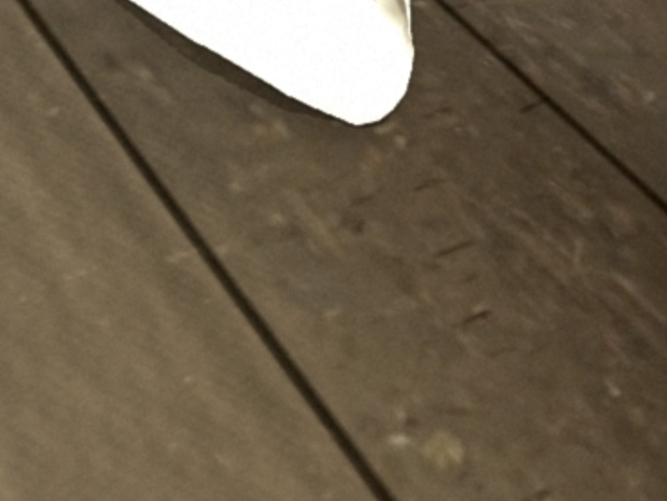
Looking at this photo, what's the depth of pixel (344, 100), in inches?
15.3 inches
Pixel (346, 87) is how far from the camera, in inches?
15.2 inches
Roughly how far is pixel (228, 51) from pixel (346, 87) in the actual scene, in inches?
1.8 inches
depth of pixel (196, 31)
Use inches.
15.5 inches
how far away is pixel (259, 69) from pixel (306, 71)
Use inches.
0.7 inches
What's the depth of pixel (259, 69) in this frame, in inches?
15.3 inches
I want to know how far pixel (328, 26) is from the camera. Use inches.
15.3 inches
